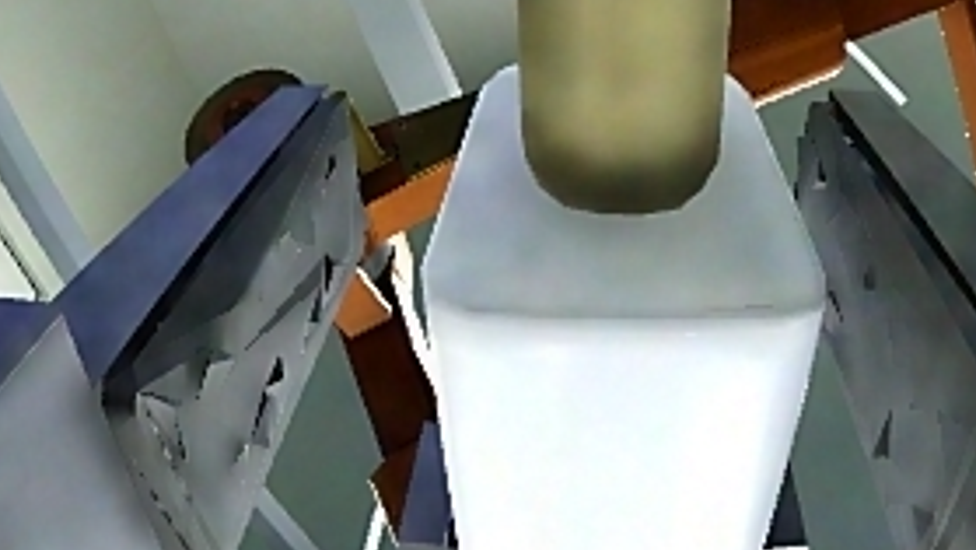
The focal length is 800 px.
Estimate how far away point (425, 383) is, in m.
0.357
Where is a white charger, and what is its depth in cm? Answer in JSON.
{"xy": [627, 418], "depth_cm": 4.5}
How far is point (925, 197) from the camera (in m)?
0.048
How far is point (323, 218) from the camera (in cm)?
5.9
